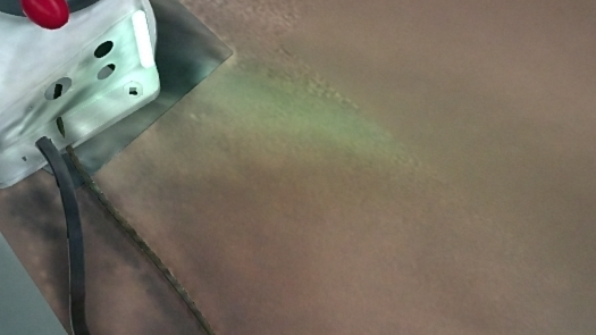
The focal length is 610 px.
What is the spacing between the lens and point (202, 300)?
0.457m

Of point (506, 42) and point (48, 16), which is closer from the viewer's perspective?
point (48, 16)

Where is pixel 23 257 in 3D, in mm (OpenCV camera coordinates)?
(-199, 65, 441)

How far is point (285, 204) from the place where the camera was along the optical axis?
1.653 feet

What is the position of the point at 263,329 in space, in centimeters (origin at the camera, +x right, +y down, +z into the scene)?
(-2.6, 12.3, 45.9)

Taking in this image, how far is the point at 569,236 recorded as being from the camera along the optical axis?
554 millimetres

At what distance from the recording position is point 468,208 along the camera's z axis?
542mm

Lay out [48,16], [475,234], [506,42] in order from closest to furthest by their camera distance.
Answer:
[48,16] < [475,234] < [506,42]

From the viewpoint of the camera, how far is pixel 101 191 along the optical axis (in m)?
0.474

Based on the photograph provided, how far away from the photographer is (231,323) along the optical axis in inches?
17.93

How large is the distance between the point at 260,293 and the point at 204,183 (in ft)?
0.327

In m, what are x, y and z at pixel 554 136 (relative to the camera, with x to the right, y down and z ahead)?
(0.246, -0.029, 0.595)

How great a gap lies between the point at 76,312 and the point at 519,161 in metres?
0.405

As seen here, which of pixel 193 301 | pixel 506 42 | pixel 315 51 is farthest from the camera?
pixel 506 42

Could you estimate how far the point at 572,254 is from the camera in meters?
0.547

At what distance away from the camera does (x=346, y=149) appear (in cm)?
53.8

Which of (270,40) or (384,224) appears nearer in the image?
(384,224)

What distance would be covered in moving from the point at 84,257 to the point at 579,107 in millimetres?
485

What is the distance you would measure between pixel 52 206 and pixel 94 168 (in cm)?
4.2

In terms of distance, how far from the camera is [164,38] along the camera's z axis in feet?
1.766

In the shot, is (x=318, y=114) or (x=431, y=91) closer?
(x=318, y=114)

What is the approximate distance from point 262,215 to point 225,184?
4.0cm

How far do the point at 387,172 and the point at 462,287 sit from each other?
0.116 metres
